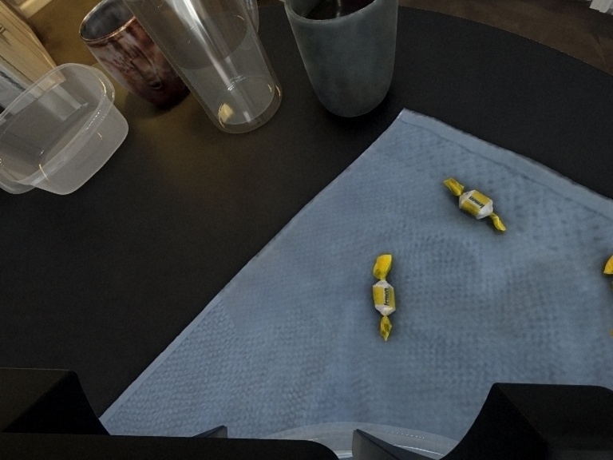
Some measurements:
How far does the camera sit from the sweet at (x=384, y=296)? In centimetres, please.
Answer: approximately 22.1 cm
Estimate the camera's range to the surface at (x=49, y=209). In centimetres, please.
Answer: approximately 39.3 cm
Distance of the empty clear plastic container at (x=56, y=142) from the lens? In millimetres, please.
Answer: approximately 449 mm
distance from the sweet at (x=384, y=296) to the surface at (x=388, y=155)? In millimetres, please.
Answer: approximately 132 mm
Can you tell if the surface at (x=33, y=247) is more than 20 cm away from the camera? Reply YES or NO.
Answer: YES
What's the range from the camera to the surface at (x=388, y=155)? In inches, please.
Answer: approximately 11.1 in
